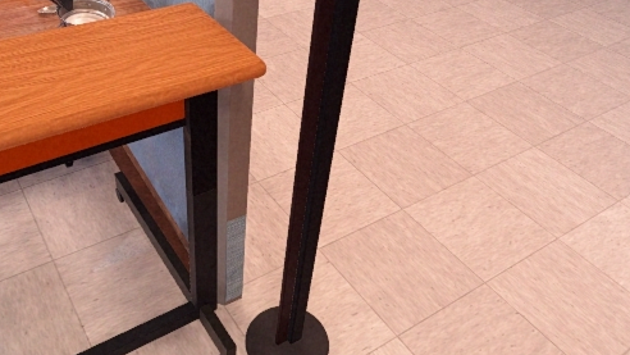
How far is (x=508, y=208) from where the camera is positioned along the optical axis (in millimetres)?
1718

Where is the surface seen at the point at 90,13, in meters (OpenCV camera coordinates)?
(-0.419, -0.305, 1.000)

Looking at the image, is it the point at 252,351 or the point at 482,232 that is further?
the point at 482,232

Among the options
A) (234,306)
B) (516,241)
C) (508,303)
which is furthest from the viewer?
(516,241)

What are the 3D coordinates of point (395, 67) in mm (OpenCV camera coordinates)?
(318, -445, 2282)

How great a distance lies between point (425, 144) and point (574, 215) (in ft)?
1.591

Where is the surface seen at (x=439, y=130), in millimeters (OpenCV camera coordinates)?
(428, -165, 1983)

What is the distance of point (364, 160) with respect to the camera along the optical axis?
180.9cm

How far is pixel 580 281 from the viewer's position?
5.036 ft

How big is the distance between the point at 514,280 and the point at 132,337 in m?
0.963

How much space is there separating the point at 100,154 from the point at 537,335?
4.263 feet

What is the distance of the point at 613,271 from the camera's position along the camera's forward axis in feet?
5.174

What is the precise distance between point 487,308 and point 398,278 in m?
0.219

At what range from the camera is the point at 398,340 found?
1.328 m

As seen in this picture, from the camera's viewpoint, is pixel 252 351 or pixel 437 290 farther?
pixel 437 290

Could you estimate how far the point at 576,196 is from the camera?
179.4 cm

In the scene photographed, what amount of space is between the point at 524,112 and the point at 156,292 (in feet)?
4.875

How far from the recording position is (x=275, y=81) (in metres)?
2.110

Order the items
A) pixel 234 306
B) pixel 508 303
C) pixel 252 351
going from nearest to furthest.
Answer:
pixel 252 351 → pixel 234 306 → pixel 508 303

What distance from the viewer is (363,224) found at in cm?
159.3

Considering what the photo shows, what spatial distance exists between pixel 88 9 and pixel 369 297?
3.007ft

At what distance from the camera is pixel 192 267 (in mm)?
1130

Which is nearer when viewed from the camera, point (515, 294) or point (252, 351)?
point (252, 351)
